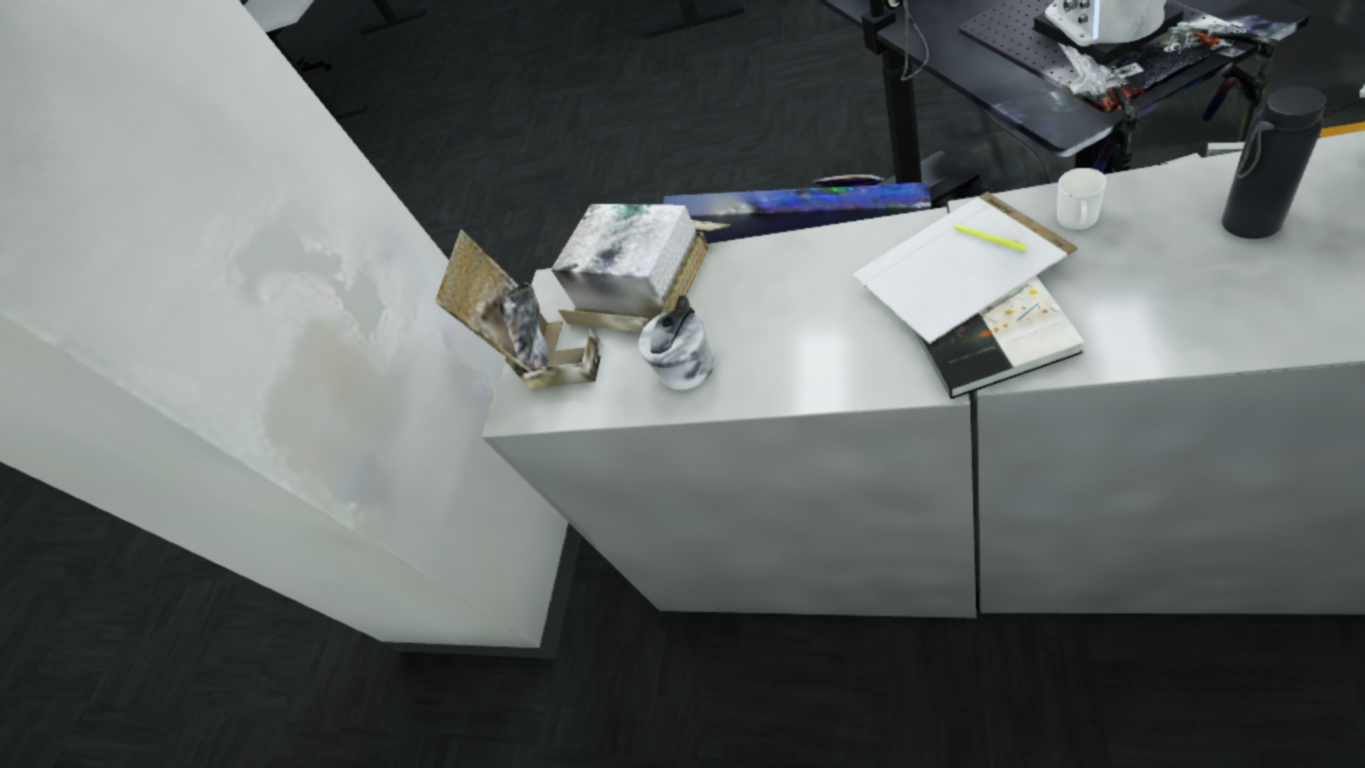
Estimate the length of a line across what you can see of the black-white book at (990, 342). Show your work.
Actual span ≈ 22.1 cm
Opposite edges: (933, 367), (1063, 312)
Span in the image = √((1063 - 933)² + (367 - 312)²) = 141 px
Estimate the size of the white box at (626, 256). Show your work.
Actual span ≈ 25.9 cm
Opposite edges: (562, 250), (684, 262)
Span in the image = √((684 - 562)² + (262 - 250)²) = 123 px
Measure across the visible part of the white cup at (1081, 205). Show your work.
Actual span ≈ 10.4 cm
Opposite edges: (1081, 168), (1081, 229)
Span in the image = 229 - 168 = 61 px
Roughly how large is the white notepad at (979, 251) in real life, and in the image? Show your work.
Actual span ≈ 30.1 cm
Opposite edges: (890, 309), (1032, 218)
Span in the image = √((1032 - 890)² + (309 - 218)²) = 169 px
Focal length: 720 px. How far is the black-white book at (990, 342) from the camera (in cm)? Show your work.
Distance from the camera = focal length · actual span / span in the image = 720 · 22.1 / 141 = 112.9 cm
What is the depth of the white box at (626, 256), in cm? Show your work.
Distance from the camera = focal length · actual span / span in the image = 720 · 25.9 / 123 = 151.6 cm
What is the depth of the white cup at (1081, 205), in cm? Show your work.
Distance from the camera = focal length · actual span / span in the image = 720 · 10.4 / 61 = 122.8 cm
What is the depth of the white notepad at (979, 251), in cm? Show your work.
Distance from the camera = focal length · actual span / span in the image = 720 · 30.1 / 169 = 128.2 cm
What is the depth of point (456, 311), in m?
1.325
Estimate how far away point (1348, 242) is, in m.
1.100
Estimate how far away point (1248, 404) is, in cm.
109.7
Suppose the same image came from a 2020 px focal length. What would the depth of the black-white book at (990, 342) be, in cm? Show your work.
Distance from the camera = focal length · actual span / span in the image = 2020 · 22.1 / 141 = 316.6 cm
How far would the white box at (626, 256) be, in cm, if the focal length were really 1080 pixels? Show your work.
Distance from the camera = focal length · actual span / span in the image = 1080 · 25.9 / 123 = 227.4 cm
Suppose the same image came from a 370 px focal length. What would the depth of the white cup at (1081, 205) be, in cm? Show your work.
Distance from the camera = focal length · actual span / span in the image = 370 · 10.4 / 61 = 63.1 cm
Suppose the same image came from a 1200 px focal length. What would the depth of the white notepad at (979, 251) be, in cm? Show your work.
Distance from the camera = focal length · actual span / span in the image = 1200 · 30.1 / 169 = 213.7 cm
